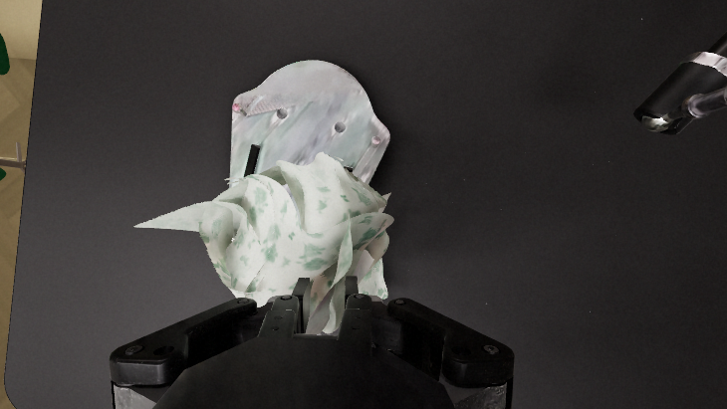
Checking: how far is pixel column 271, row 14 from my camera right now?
~406 millimeters

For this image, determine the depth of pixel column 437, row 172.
~404 millimeters

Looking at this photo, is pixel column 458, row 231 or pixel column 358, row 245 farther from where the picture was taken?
pixel column 458, row 231

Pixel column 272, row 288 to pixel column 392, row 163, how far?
~247 millimeters

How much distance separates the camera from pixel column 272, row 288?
~196 millimeters

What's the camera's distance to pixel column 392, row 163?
~403 millimeters

